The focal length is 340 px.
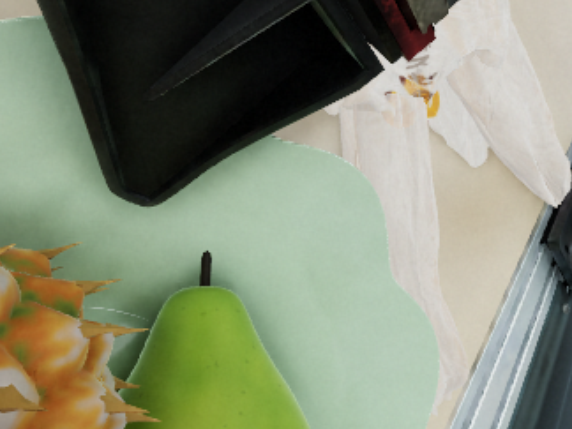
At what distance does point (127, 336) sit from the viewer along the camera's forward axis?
14.0 centimetres

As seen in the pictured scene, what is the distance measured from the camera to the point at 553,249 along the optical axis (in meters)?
0.26

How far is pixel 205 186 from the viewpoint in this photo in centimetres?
11.6

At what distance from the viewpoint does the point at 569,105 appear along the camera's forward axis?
12.81 inches

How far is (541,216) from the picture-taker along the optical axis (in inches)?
10.98

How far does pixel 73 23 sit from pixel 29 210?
59 mm

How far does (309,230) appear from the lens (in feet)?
0.42

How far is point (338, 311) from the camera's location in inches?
5.36

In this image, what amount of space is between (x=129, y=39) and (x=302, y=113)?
0.04m

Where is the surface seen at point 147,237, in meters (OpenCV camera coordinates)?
(-0.039, 0.005, 0.125)

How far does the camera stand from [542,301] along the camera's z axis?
0.27m

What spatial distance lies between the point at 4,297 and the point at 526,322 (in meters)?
0.32

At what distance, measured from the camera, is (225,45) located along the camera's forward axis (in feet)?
0.23

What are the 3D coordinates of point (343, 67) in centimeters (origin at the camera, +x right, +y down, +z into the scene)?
(1.5, -3.5, 7.5)

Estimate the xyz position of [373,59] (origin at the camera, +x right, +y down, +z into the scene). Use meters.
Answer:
(0.020, -0.034, 0.067)
